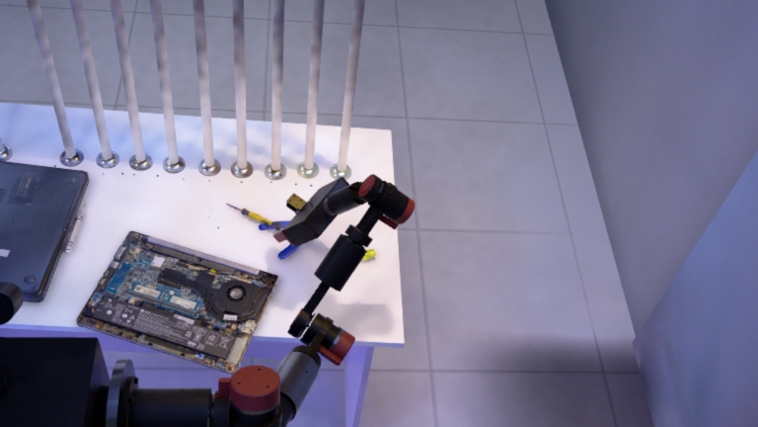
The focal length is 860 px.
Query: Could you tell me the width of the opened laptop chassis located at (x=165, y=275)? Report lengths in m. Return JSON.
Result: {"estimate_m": 0.33}
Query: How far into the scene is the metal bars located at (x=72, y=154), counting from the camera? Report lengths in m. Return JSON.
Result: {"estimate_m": 1.92}
